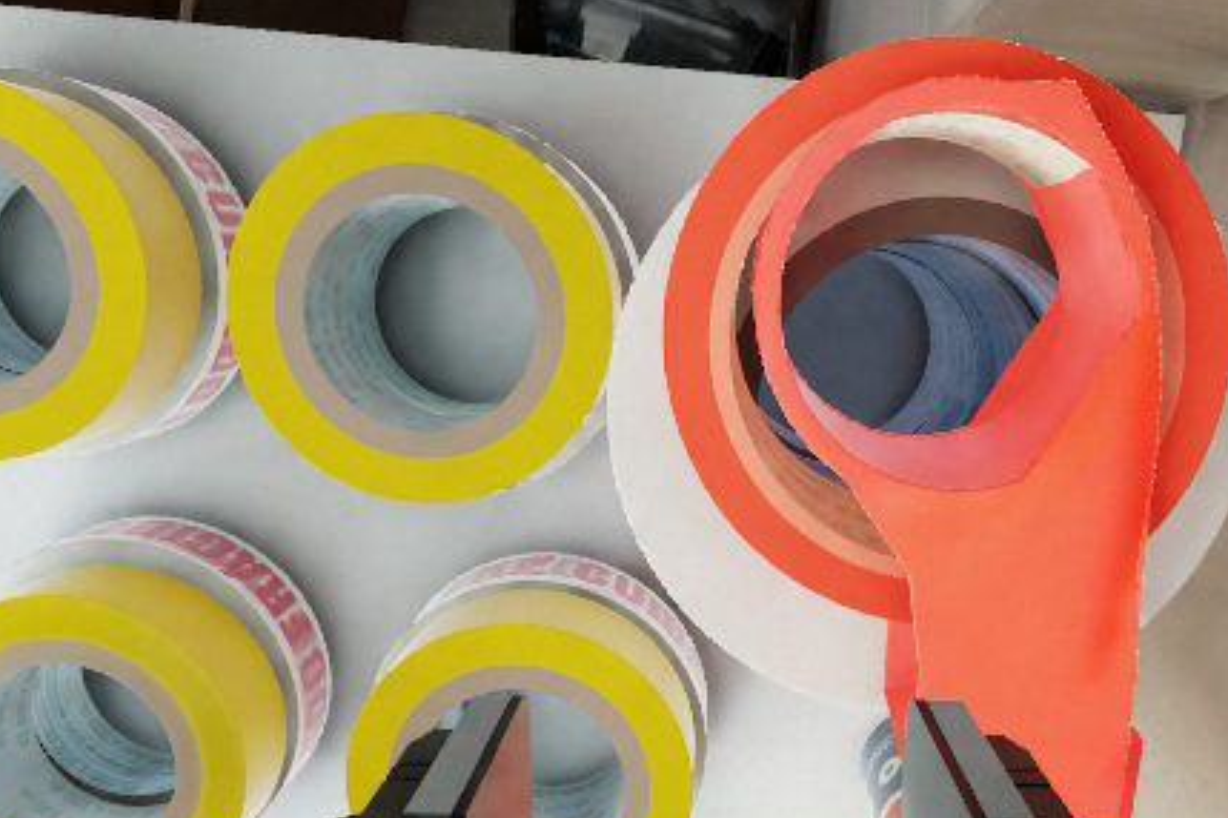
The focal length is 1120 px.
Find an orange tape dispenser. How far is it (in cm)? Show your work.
Position in the image: (1049, 647)
Endpoints: (661, 351), (1199, 469)
Size in the image = sqrt((1199 - 661)^2 + (469 - 351)^2) = 551 px
True size: about 9.8 cm
Distance from the camera = focal length * true size / size in the image = 1120 * 9.8 / 551 = 19.9 cm
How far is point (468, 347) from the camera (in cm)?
45.9
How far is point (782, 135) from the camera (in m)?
0.189
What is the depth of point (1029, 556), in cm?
20.0
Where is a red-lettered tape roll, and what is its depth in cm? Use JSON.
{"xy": [204, 567], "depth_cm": 43.9}
